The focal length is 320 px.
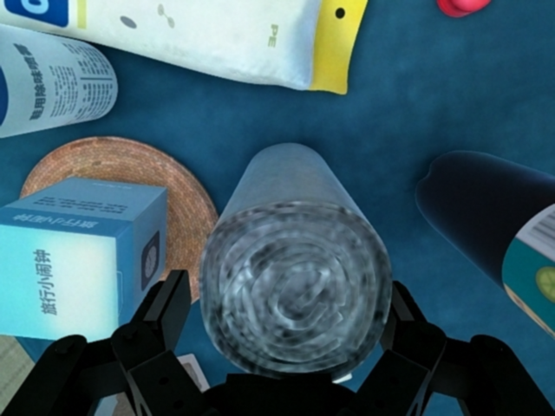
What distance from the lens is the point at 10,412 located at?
0.084 m

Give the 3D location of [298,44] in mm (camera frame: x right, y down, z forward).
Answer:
(12, -92, 182)

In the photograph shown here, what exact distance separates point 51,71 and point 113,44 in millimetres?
41

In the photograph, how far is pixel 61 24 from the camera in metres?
0.172

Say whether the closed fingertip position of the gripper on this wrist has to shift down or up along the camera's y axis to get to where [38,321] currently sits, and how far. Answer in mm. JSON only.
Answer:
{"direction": "down", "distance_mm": 27}

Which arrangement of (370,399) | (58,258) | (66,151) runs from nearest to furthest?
(370,399)
(58,258)
(66,151)

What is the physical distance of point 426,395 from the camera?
4.33 inches

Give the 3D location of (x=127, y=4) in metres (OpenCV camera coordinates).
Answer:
(-0.076, -0.103, 0.164)

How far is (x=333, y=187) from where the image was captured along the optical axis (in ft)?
0.430

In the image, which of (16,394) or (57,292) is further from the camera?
(57,292)

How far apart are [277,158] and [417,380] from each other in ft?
0.413

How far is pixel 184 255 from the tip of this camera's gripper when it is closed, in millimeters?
122

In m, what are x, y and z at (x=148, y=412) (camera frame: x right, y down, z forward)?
(-0.032, 0.051, 0.081)

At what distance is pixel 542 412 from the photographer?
0.275 feet

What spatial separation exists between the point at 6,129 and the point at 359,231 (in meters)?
0.151

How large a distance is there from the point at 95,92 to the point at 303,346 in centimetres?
18.0

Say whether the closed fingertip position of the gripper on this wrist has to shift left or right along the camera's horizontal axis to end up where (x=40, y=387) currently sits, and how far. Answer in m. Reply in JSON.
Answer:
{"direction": "left", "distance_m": 0.067}

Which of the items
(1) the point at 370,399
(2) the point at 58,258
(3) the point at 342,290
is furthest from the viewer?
(2) the point at 58,258

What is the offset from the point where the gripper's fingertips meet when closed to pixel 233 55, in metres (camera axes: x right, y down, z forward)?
(-0.024, -0.118, 0.015)

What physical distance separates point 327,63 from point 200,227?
0.479ft

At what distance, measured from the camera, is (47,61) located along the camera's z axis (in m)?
0.150

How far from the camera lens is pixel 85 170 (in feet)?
0.763

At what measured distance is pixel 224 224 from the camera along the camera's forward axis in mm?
108

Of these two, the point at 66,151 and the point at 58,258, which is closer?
the point at 58,258

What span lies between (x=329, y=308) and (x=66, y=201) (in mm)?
165

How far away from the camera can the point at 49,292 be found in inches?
6.71
